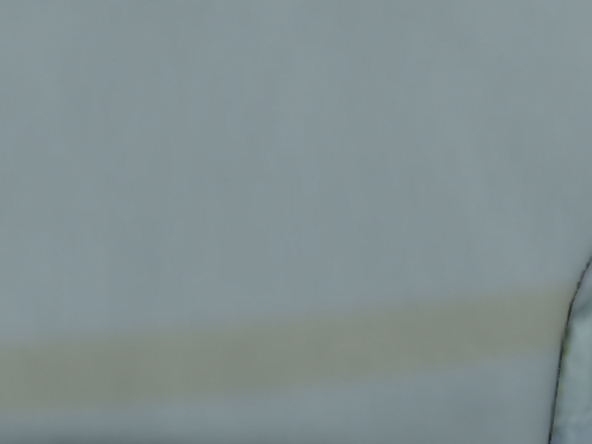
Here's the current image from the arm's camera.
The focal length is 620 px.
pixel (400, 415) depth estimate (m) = 0.13
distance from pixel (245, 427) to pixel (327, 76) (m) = 0.07
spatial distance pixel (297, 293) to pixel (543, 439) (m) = 0.07
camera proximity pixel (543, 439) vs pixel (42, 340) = pixel (42, 340)
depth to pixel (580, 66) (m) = 0.14
